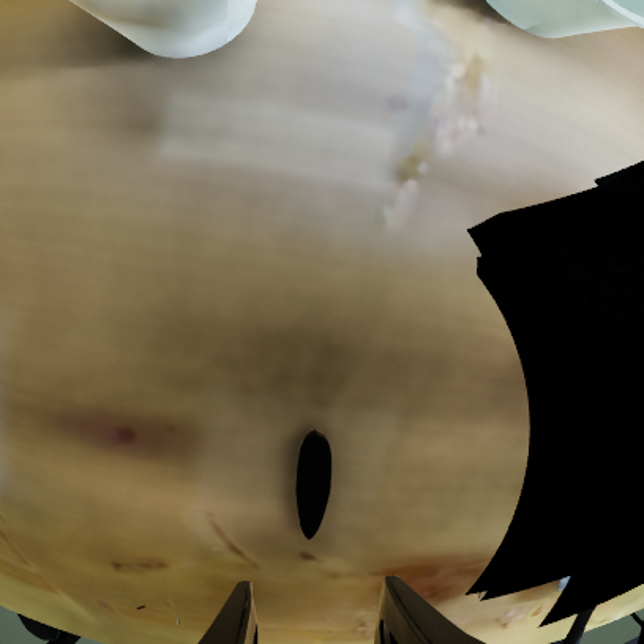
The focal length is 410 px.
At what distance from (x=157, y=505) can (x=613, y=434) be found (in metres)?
0.16

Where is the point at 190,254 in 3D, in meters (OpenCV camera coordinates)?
(-0.041, -0.021, 0.120)

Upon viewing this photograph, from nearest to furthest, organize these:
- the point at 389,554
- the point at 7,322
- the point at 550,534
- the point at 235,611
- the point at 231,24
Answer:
the point at 550,534 → the point at 235,611 → the point at 231,24 → the point at 7,322 → the point at 389,554

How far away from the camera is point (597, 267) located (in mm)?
15

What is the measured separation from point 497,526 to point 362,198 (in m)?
0.15

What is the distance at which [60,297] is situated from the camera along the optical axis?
11.7 cm

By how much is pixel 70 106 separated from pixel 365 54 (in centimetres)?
10.0

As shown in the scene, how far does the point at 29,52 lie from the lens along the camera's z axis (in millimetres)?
96

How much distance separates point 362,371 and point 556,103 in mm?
128

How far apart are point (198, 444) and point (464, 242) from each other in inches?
4.53

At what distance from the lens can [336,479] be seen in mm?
143

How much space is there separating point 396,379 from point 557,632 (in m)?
0.26

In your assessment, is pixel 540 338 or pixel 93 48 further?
pixel 93 48

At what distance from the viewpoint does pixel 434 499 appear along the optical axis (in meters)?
0.15

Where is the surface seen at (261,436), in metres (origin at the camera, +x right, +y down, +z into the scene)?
(-0.021, 0.040, 0.136)

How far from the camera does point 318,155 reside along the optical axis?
119 millimetres

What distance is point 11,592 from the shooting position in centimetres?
14.2

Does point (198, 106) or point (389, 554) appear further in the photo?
point (389, 554)

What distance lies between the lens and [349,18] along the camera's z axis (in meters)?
0.11

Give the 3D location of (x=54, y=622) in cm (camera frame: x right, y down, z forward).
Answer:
(-14.5, 17.4, 14.9)

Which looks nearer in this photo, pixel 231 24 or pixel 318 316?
pixel 231 24

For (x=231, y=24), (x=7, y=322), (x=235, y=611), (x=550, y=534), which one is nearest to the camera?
(x=550, y=534)

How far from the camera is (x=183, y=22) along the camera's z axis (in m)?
0.08
